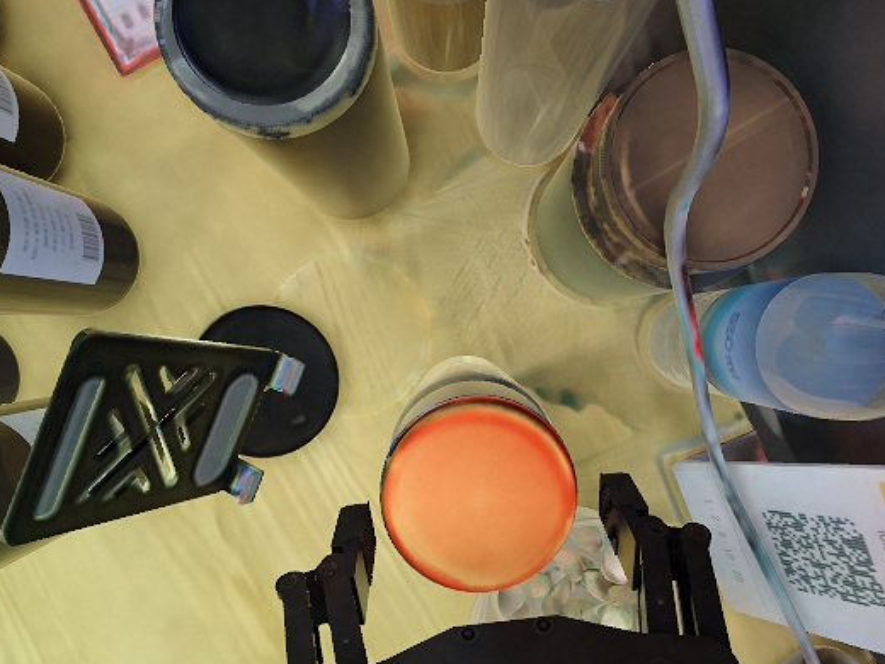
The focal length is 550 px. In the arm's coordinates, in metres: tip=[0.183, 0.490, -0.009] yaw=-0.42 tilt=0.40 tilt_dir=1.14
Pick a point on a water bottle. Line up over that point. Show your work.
Water bottle: pixel (775, 329)
Going straight down, the gripper lands at: (481, 476)
Error right in the image ~ 0.125 m
Error up in the image ~ 0.041 m
Image right, in the arm's axes = (cos(yaw), sin(yaw)) = (cos(-0.42), sin(-0.42)) = (0.913, -0.408)
Image up, in the arm's axes = (-sin(yaw), cos(yaw)) = (0.408, 0.913)
Move = error right * image right + error up * image up = 0.125 * (0.913, -0.408) + 0.041 * (0.408, 0.913) = (0.131, -0.014) m
Goal = tip + move = (0.183, 0.490) + (0.131, -0.014) = (0.314, 0.476) m
Length of the move = sqrt(0.131**2 + (-0.014)**2) = 0.132 m
Lined up before the move (within 0.02 m)? 0.132 >= 0.02, so no
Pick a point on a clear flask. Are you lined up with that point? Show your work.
Clear flask: pixel (545, 70)
Going straight down, the gripper lands at: (481, 476)
Error right in the image ~ 0.046 m
Error up in the image ~ 0.156 m
Image right, in the arm's axes = (cos(yaw), sin(yaw)) = (cos(-0.42), sin(-0.42)) = (0.913, -0.408)
Image up, in the arm's axes = (-sin(yaw), cos(yaw)) = (0.408, 0.913)
Move = error right * image right + error up * image up = 0.046 * (0.913, -0.408) + 0.156 * (0.408, 0.913) = (0.106, 0.124) m
Goal = tip + move = (0.183, 0.490) + (0.106, 0.124) = (0.289, 0.614) m
Length of the move = sqrt(0.106**2 + 0.124**2) = 0.163 m
Lined up (within 0.02 m)? 0.163 >= 0.02, so no
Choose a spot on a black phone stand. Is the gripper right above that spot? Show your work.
Black phone stand: pixel (242, 378)
Going straight down, the gripper lands at: (481, 476)
Error right in the image ~ -0.096 m
Error up in the image ~ 0.046 m
Image right, in the arm's axes = (cos(yaw), sin(yaw)) = (cos(-0.42), sin(-0.42)) = (0.913, -0.408)
Image up, in the arm's axes = (-sin(yaw), cos(yaw)) = (0.408, 0.913)
Move = error right * image right + error up * image up = -0.096 * (0.913, -0.408) + 0.046 * (0.408, 0.913) = (-0.069, 0.081) m
Goal = tip + move = (0.183, 0.490) + (-0.069, 0.081) = (0.114, 0.571) m
Length of the move = sqrt((-0.069)**2 + 0.081**2) = 0.106 m
Lined up (within 0.02 m)? 0.106 >= 0.02, so no
